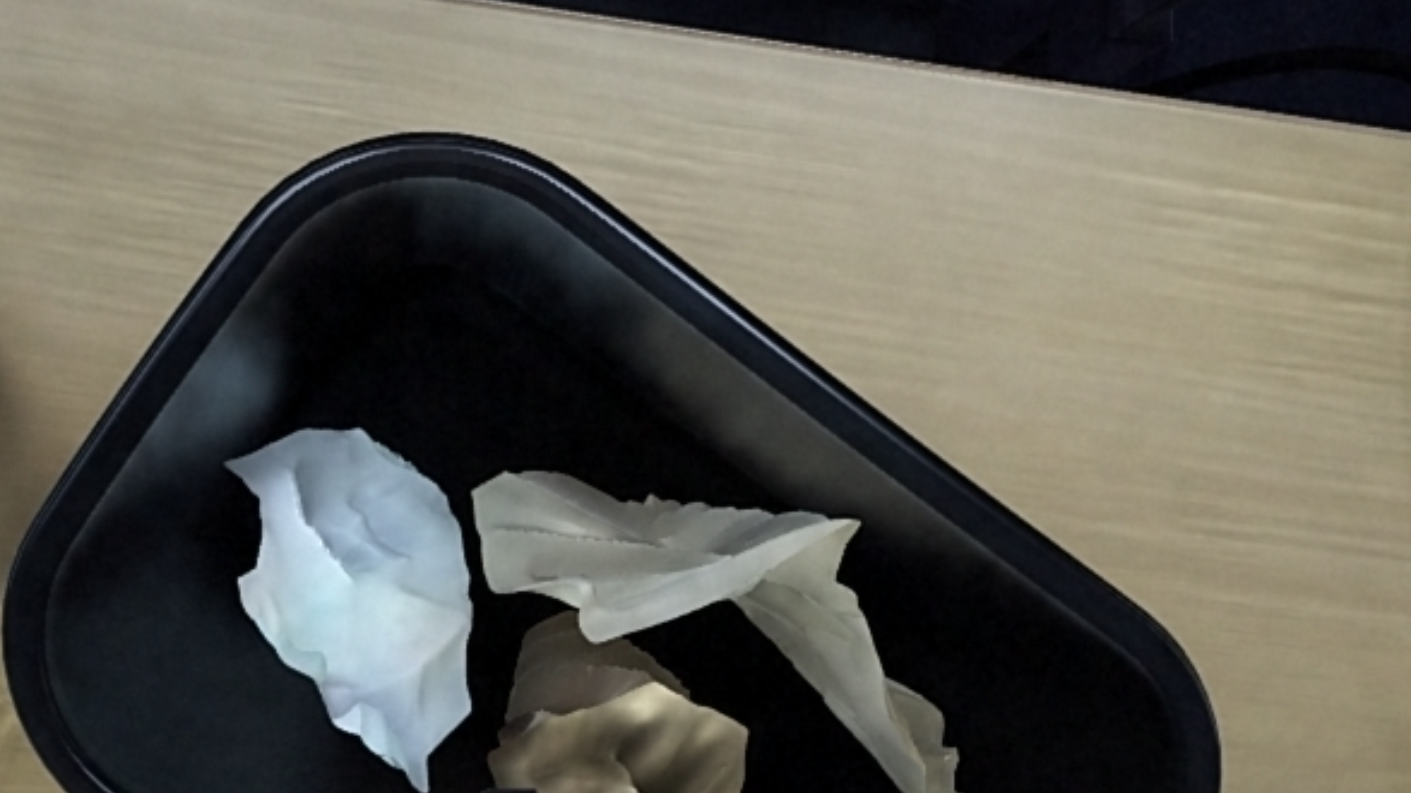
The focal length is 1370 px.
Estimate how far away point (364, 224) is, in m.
0.247
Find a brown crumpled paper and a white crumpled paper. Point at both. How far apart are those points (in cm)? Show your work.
Brown crumpled paper: pixel (662, 767), depth ≈ 26.6 cm
White crumpled paper: pixel (390, 618), depth ≈ 25.3 cm
Offset in the image plane ≈ 5.9 cm
Depth offset = 26.6 − 25.3 = 1.3 cm
Straight-line distance = √(offset in the image plane² + depth offset²) = √(5.9² + 1.3²) = 6.0 cm
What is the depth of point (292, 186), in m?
0.206
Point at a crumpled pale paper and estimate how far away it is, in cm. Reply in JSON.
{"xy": [650, 553], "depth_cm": 24.5}
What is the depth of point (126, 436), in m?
0.211
